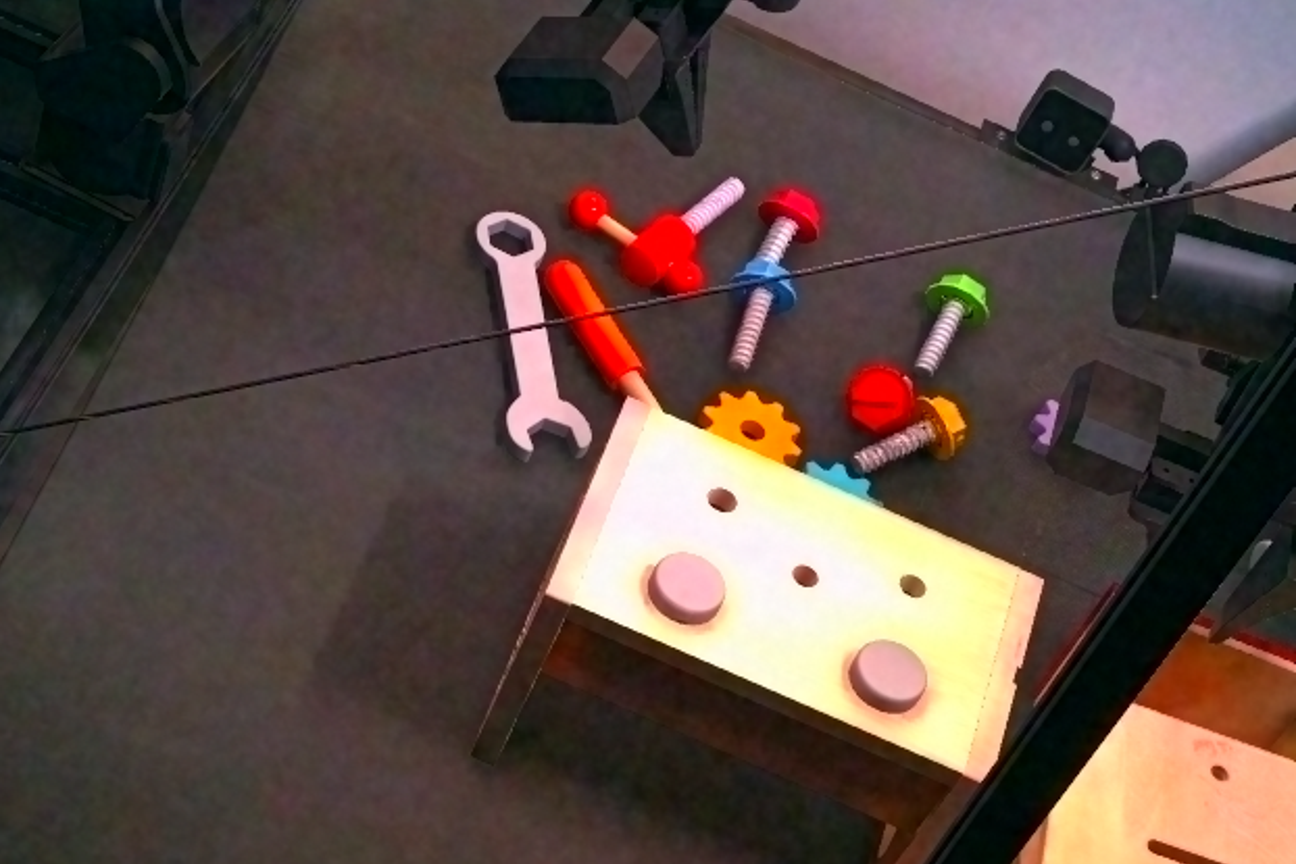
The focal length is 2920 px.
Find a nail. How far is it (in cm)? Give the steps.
Pixel: (692, 590)
Edges: (652, 571), (720, 605)
Span in the image = √((720 − 652)² + (605 − 571)²) = 76 px
Real span ≈ 3.3 cm
Depth = focal length × real span / span in the image = 2920 × 3.3 / 76 = 126.8 cm
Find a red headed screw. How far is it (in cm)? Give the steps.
Pixel: (884, 411)
Edges: (848, 389), (912, 410)
Span in the image = √((912 − 848)² + (410 − 389)²) = 67 px
Real span ≈ 3.5 cm
Depth = focal length × real span / span in the image = 2920 × 3.5 / 67 = 152.5 cm
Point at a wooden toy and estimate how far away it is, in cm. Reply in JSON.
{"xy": [586, 633], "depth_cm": 126.2}
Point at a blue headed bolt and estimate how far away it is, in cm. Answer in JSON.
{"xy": [774, 298], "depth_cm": 154.9}
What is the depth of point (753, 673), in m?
1.247
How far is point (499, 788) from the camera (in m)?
1.335
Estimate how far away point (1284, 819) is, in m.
1.301
